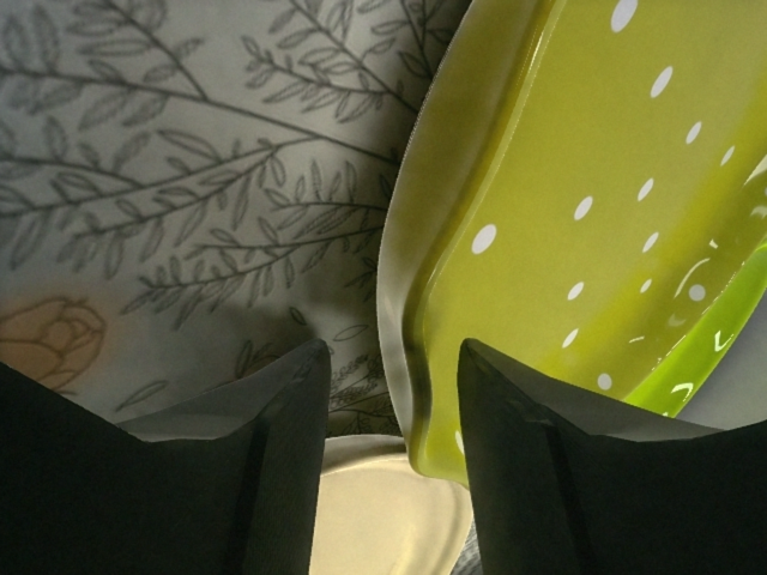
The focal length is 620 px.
point (725,333) horizontal side vs hand: right
point (556,139) separation from fingertips: 2 inches
fingers to point (725,333) forward along the gripper's axis: 6 inches
